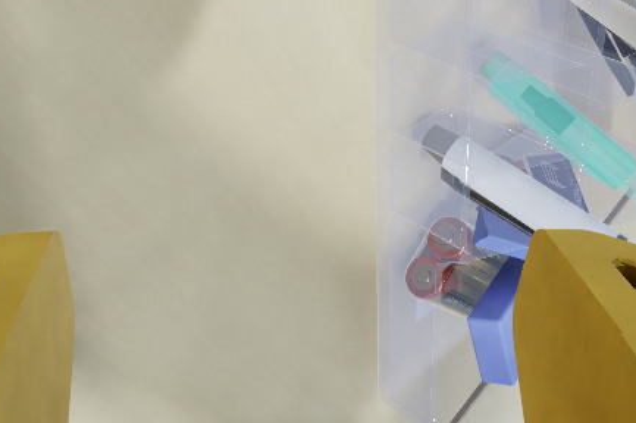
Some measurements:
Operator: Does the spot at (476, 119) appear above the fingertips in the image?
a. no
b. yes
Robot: b
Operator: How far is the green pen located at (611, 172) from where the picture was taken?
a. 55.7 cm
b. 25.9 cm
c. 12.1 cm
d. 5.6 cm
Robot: b
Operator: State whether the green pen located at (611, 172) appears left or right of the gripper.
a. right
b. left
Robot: a
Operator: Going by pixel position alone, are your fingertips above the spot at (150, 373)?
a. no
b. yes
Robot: b
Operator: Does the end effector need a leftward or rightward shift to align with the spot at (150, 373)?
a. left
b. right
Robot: a
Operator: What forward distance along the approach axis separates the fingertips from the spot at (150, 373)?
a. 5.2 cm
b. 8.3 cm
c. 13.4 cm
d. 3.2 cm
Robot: b
